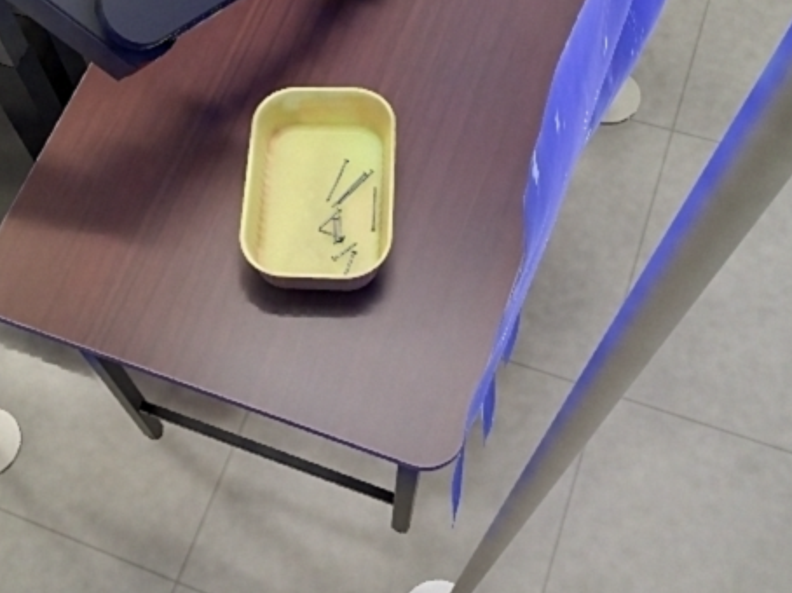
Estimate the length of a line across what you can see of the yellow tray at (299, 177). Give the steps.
Physical size: about 16.9 cm
Edge pixels: (245, 185), (394, 190)
Apparent size = sqrt((394 - 245)^2 + (190 - 185)^2) = 149 px
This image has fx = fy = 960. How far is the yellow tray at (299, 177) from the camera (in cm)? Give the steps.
Depth = focal length * physical size / apparent size = 960 * 16.9 / 149 = 108.9 cm
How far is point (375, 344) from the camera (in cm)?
108.0
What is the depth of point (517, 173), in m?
1.150
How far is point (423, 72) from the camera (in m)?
1.223
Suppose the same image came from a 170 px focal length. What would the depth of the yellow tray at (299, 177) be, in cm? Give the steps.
Depth = focal length * physical size / apparent size = 170 * 16.9 / 149 = 19.3 cm
